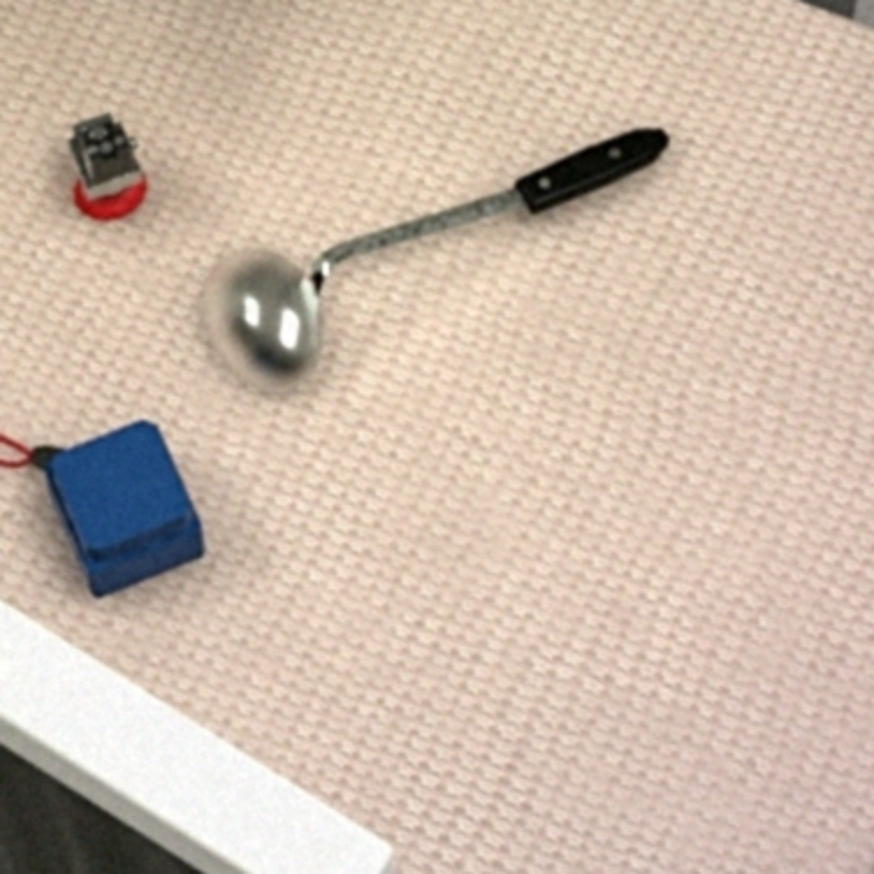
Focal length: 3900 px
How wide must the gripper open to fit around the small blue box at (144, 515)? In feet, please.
0.2

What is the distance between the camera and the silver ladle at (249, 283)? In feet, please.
6.3

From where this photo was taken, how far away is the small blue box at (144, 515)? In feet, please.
6.0

